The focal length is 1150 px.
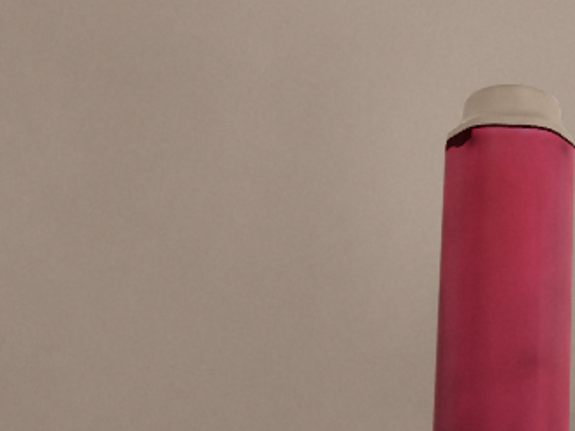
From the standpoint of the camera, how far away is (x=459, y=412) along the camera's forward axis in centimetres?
11.5

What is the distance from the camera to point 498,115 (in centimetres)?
12.2

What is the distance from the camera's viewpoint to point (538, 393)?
0.11 m

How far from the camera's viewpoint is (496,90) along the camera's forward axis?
0.409 feet

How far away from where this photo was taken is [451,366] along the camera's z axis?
0.12m

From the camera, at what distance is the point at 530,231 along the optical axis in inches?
4.64

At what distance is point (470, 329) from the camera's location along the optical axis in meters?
0.12

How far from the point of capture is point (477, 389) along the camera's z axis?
0.375 ft
